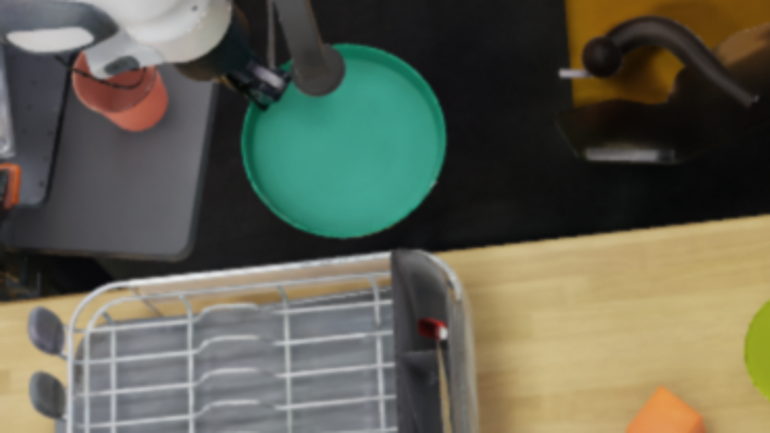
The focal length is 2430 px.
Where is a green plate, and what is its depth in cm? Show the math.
Position in the image: (383, 165)
Edge pixels: (265, 203), (430, 89)
Size in pixels = √((430 − 265)² + (203 − 89)²) = 201 px
True size ≈ 18.3 cm
Depth = focal length × true size ÷ size in pixels = 2430 × 18.3 ÷ 201 = 221.2 cm
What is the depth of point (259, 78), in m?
2.132
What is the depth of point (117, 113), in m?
2.250
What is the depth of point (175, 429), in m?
2.236
